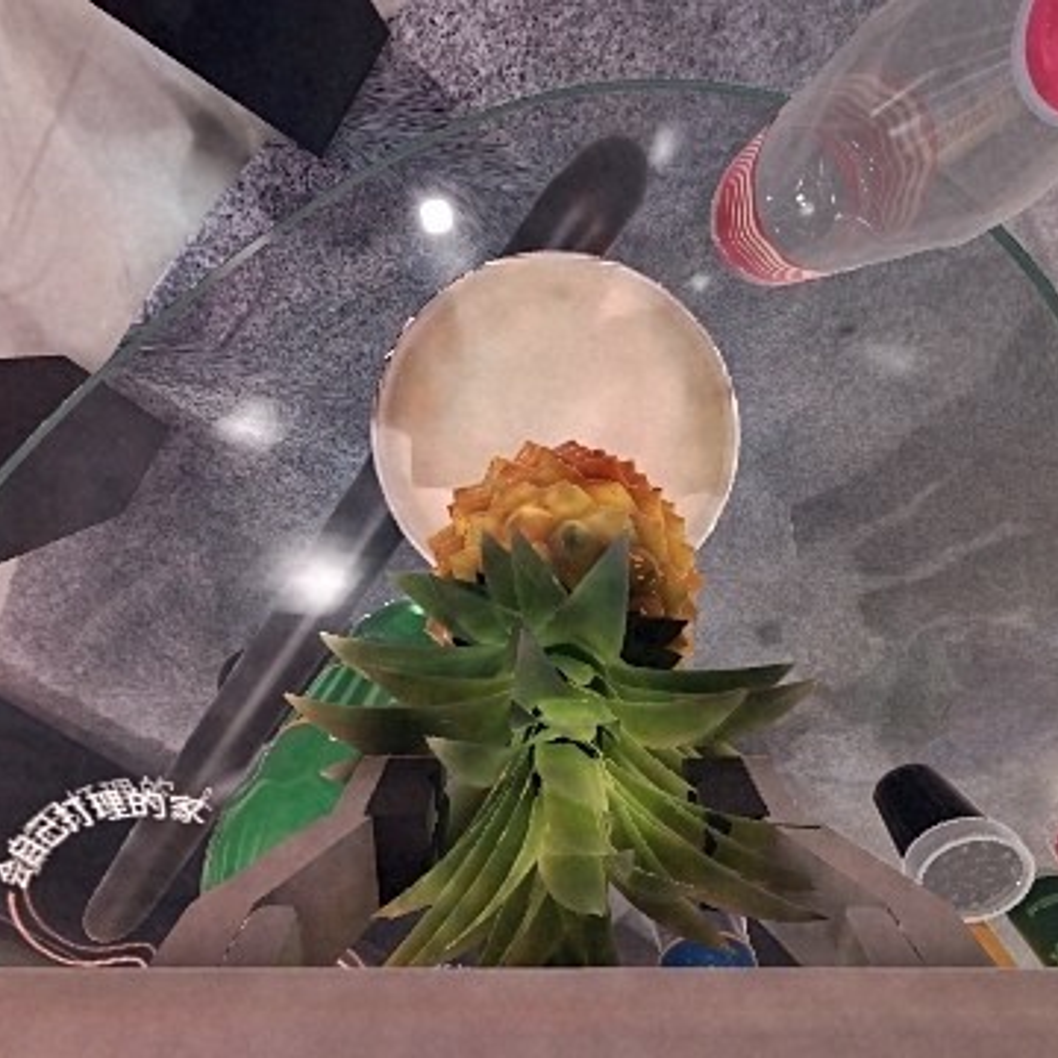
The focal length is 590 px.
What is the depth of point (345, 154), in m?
0.626
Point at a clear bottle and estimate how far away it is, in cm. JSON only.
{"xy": [953, 86], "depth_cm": 12.3}
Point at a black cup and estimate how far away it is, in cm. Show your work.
Location: (918, 800)
Edges: (882, 821), (954, 787)
Size in pixels = √((954 - 882)² + (821 - 787)²) = 80 px
Real size ≈ 4.9 cm
Depth = focal length · real size / size in pixels = 590 · 4.9 / 80 = 36.1 cm
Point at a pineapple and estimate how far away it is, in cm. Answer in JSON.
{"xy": [553, 768], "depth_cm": 9.5}
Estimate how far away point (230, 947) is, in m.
0.066
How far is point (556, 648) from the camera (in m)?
0.138
